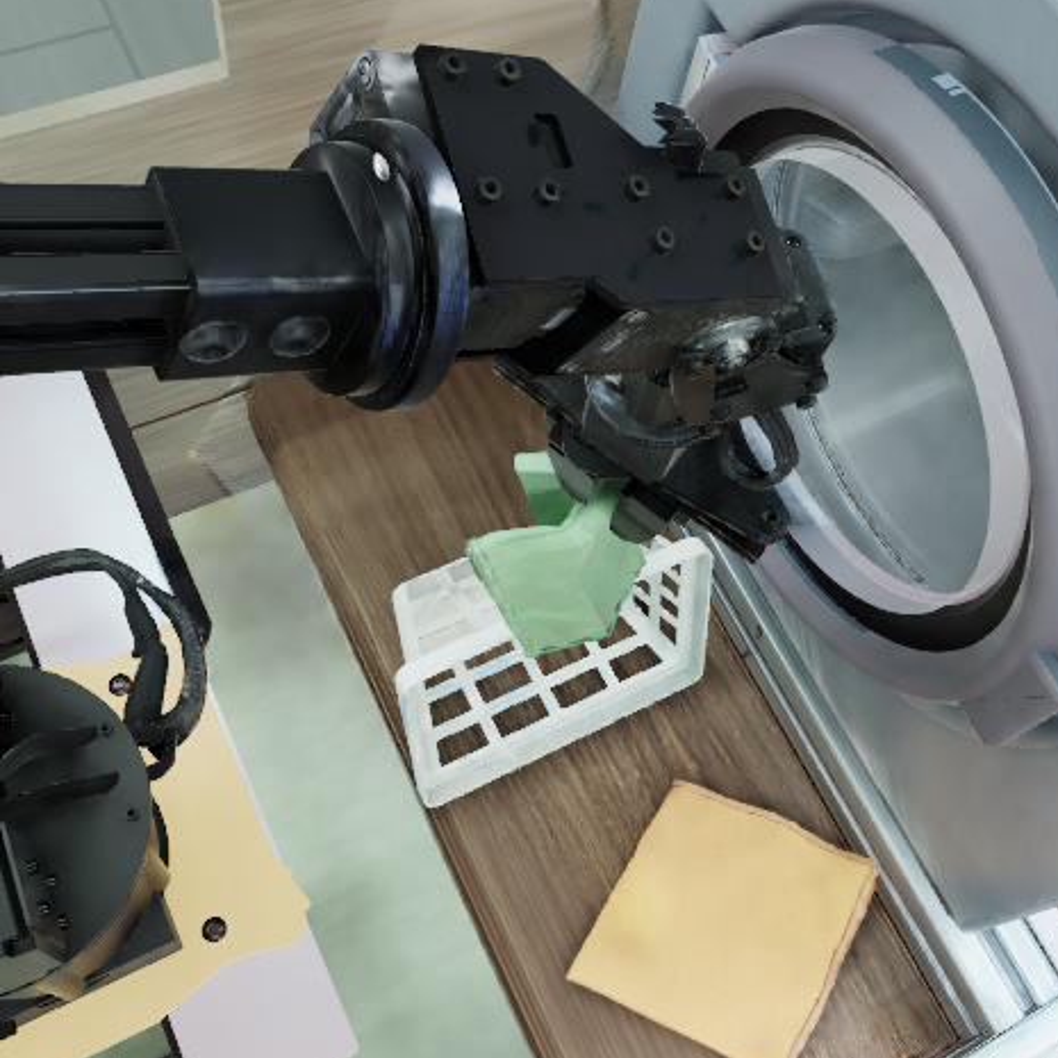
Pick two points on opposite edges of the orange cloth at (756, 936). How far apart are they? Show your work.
True span: about 10.4 cm
Edge pixels: (623, 872), (837, 976)
Apparent span = sqrt((837 - 623)^2 + (976 - 872)^2) = 238 px
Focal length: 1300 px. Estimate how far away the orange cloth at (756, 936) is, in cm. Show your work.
Depth = focal length * true span / apparent span = 1300 * 10.4 / 238 = 56.8 cm
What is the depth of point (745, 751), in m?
0.626
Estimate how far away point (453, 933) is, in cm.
69.5
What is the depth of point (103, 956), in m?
0.428
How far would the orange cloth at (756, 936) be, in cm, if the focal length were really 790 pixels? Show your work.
Depth = focal length * true span / apparent span = 790 * 10.4 / 238 = 34.5 cm
